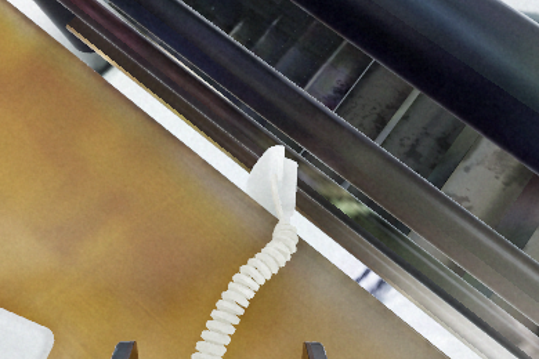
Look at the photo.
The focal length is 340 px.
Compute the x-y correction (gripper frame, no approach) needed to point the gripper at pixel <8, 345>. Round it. Left 10 centimeters, down 2 centimeters.
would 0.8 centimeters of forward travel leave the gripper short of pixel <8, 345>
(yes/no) Yes.
